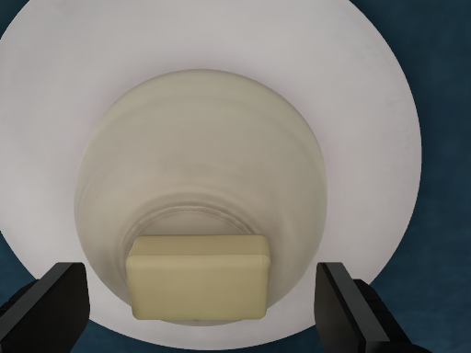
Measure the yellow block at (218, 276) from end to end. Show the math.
Real span ~ 4.2 cm
Edge pixels: (126, 276), (269, 276)
Span in pixels = 269 - 126 = 143 px
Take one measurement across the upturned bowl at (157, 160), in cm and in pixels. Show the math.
Real span ~ 9.3 cm
Edge pixels: (74, 186), (327, 190)
Span in pixels = sqrt((327 - 74)**2 + (190 - 186)**2) = 253 px
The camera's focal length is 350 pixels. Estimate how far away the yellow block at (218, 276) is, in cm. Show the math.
Depth = focal length * real span / span in pixels = 350 * 4.2 / 143 = 10.3 cm
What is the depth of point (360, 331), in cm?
7.6
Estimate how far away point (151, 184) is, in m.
0.11
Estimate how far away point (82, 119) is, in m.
0.16
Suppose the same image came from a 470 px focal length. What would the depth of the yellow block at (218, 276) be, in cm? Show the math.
Depth = focal length * real span / span in pixels = 470 * 4.2 / 143 = 13.8 cm
